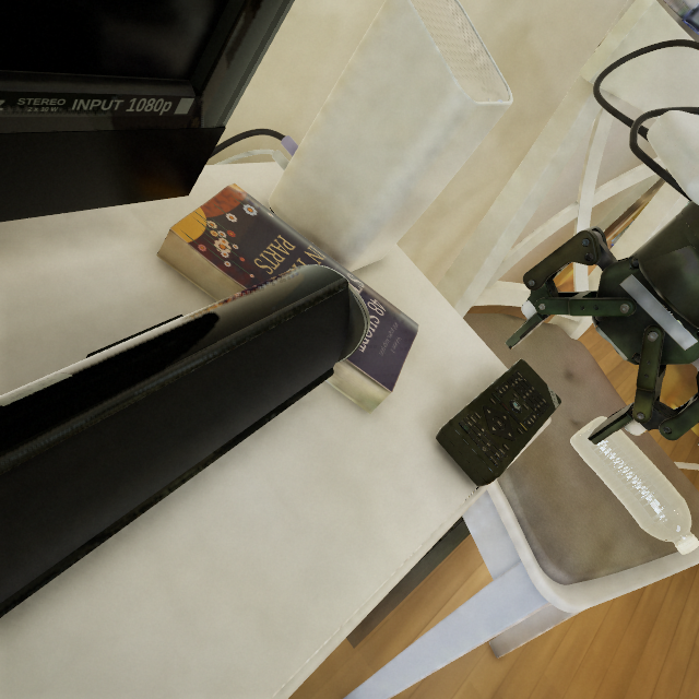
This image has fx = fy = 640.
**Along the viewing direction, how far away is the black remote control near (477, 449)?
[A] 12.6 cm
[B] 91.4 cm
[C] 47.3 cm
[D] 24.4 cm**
C

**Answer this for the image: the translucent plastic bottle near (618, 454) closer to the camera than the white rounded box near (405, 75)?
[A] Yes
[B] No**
B

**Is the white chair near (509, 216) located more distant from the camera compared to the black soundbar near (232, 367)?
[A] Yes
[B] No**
A

